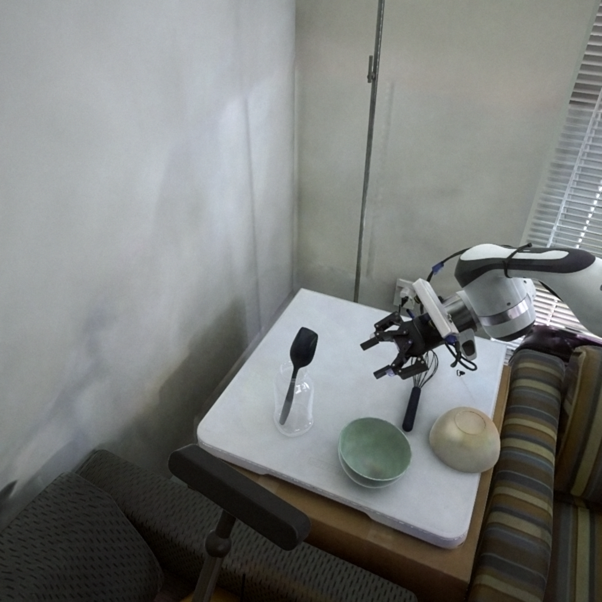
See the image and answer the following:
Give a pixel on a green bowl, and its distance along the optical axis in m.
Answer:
[366, 450], 1.157 m

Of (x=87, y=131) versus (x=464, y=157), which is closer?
(x=87, y=131)

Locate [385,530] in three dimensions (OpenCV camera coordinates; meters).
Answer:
(0.167, 0.451, 1.066)

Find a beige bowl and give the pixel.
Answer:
[477, 437]

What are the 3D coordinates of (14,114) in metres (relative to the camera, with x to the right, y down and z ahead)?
(-0.436, -0.285, 0.827)

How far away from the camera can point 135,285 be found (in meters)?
1.22

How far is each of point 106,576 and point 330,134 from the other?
4.468 feet

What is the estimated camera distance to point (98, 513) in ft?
3.30

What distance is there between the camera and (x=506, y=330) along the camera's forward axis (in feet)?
3.15

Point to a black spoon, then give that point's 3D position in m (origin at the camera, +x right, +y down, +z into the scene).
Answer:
[305, 335], at (0.009, 0.071, 1.104)

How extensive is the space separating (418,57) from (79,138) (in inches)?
38.78

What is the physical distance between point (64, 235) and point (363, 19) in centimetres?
104.0

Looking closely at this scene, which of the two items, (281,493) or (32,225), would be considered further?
(281,493)

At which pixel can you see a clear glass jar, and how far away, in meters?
(300, 407), 1.133 meters

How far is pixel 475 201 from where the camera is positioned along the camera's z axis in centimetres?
167.0

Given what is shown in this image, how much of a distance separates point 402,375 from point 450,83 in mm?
900

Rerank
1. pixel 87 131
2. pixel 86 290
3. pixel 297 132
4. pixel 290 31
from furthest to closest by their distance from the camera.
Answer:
pixel 297 132
pixel 290 31
pixel 86 290
pixel 87 131

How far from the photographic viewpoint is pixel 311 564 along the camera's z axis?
1.02 m

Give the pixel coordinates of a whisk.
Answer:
[410, 417]

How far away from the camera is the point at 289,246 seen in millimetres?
2029

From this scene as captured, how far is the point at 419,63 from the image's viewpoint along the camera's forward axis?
1514 mm

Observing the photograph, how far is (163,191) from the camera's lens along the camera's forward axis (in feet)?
4.01
